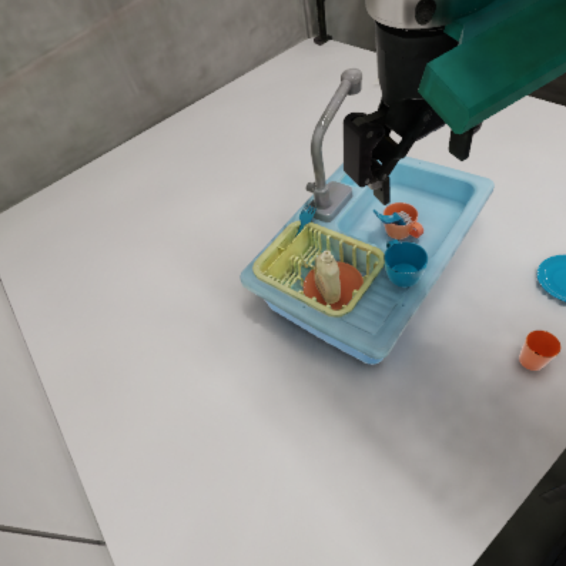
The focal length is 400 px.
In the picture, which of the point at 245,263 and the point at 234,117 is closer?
the point at 245,263

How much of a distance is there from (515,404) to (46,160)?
119.3cm

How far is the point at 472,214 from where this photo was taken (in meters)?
0.63

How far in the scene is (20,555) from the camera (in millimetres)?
391

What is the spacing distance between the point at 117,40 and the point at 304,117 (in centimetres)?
52.0

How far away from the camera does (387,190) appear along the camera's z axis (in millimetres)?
370

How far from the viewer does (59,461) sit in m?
0.59

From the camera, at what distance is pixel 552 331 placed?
60.2 centimetres

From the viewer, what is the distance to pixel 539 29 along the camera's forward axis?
0.693 feet

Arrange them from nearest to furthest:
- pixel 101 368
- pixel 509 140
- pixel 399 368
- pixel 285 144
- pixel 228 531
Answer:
1. pixel 228 531
2. pixel 399 368
3. pixel 101 368
4. pixel 509 140
5. pixel 285 144

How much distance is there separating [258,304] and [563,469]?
947mm

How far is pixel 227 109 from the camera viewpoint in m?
1.17

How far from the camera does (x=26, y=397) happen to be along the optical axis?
62.9cm

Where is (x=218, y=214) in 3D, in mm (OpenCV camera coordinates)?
(-146, -156, 895)

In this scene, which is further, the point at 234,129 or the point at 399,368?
the point at 234,129

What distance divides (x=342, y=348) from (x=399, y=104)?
40.4 cm

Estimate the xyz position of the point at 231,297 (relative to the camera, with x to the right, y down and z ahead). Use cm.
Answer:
(-9.7, 2.6, 75.0)
